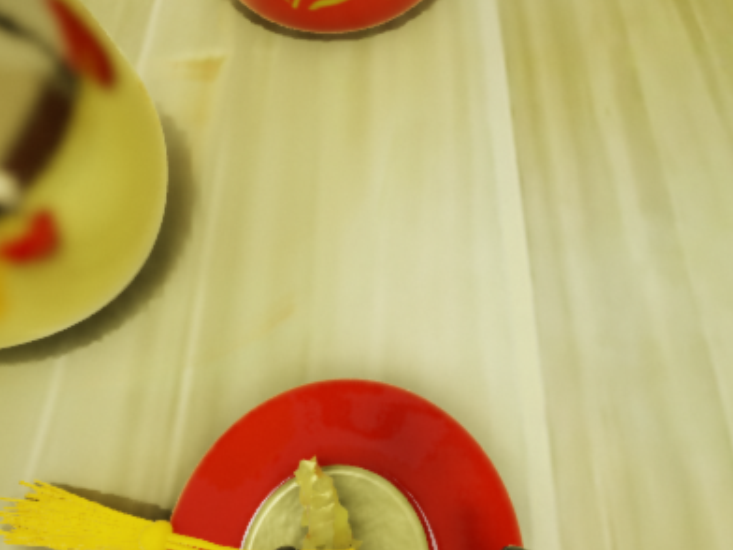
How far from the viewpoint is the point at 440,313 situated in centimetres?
18.4

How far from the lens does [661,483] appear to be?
155mm

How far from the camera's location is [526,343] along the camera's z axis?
0.18 m

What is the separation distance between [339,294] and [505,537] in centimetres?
9.7

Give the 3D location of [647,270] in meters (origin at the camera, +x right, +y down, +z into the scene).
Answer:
(0.106, -0.002, 0.185)

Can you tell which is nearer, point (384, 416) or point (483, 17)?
point (384, 416)

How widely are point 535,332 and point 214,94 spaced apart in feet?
0.58

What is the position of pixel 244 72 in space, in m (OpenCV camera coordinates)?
(-0.057, -0.095, 0.240)

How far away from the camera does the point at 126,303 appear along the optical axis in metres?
0.20

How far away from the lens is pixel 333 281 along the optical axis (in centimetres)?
19.2

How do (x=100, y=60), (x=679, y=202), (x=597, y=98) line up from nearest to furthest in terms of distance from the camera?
(x=100, y=60), (x=679, y=202), (x=597, y=98)

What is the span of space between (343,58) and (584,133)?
11.5 centimetres

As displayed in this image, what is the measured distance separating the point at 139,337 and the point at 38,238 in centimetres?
6.3

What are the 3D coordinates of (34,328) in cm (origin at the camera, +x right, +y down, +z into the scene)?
(-10.0, 1.6, 15.7)

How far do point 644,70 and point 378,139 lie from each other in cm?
12.6

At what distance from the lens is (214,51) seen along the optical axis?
246 mm

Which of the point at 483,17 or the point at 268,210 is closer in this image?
the point at 268,210

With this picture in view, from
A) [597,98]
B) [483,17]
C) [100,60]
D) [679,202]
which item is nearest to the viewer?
[100,60]

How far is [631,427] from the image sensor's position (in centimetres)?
16.3

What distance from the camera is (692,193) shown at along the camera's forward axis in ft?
0.65

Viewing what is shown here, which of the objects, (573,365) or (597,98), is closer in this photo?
(573,365)

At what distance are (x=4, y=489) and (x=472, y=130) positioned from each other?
0.22m

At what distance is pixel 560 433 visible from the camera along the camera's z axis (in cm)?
16.4
